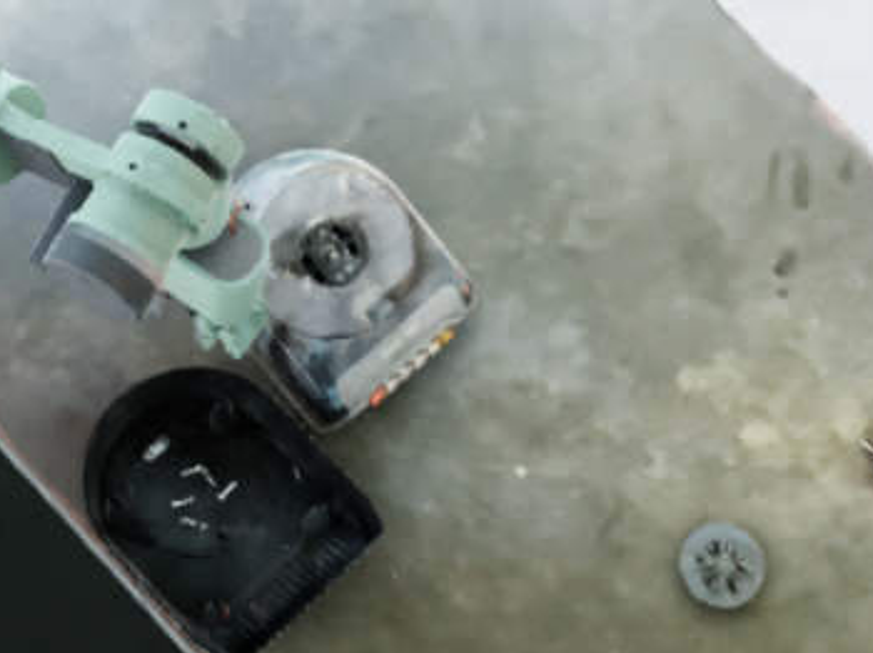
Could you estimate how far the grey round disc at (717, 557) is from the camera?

1.47 m

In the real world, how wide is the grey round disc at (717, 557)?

0.06 m

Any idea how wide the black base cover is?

0.19 m

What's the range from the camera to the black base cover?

1.46 m

